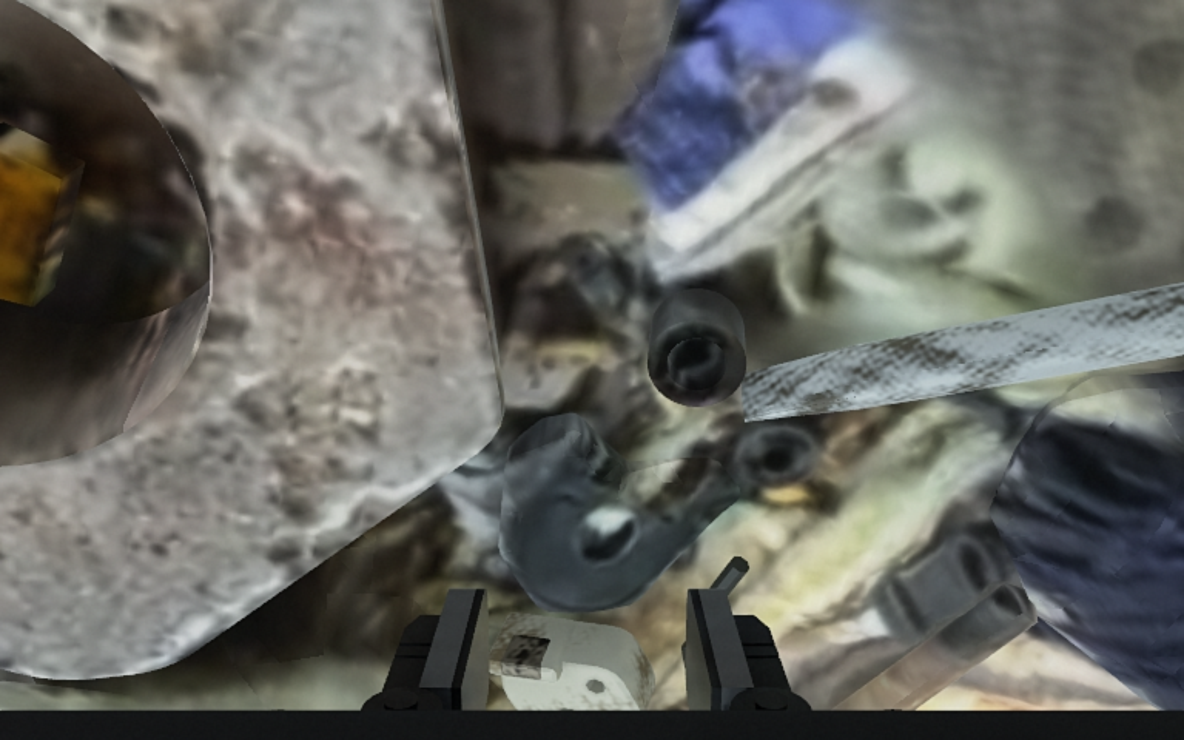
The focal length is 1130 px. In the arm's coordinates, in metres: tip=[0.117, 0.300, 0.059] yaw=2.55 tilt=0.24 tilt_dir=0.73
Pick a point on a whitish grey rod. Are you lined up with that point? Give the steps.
Whitish grey rod: pixel (973, 364)
Going straight down, the gripper lands at: (613, 359)
Gap right in the picture ≈ 0.087 m
Gap up in the picture ≈ 0.016 m
Picture right, in the arm's axes = (cos(yaw), sin(yaw)) = (cos(2.55), sin(2.55)) = (-0.830, 0.558)
Picture up, in the arm's axes = (-sin(yaw), cos(yaw)) = (-0.558, -0.830)
Move = gap right × picture right + gap up × picture up = 0.087 × (-0.830, 0.558) + 0.016 × (-0.558, -0.830) = (-0.081, 0.035) m
Goal = tip + move = (0.117, 0.300) + (-0.081, 0.035) = (0.036, 0.335) m
Length of the move = √((-0.081)² + 0.035²) = 0.088 m
Lined up (within 0.02 m)? 0.088 ≥ 0.02, so no
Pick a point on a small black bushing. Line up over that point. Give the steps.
Small black bushing: pixel (705, 356)
Going straight down, the gripper lands at: (613, 359)
Gap right in the picture ≈ 0.024 m
Gap up in the picture ≈ 0.009 m
Picture right, in the arm's axes = (cos(yaw), sin(yaw)) = (cos(2.55), sin(2.55)) = (-0.830, 0.558)
Picture up, in the arm's axes = (-sin(yaw), cos(yaw)) = (-0.558, -0.830)
Move = gap right × picture right + gap up × picture up = 0.024 × (-0.830, 0.558) + 0.009 × (-0.558, -0.830) = (-0.025, 0.006) m
Goal = tip + move = (0.117, 0.300) + (-0.025, 0.006) = (0.092, 0.306) m
Length of the move = √((-0.025)² + 0.006²) = 0.026 m
Lined up to begin with (within 0.02 m)? 0.026 ≥ 0.02, so no
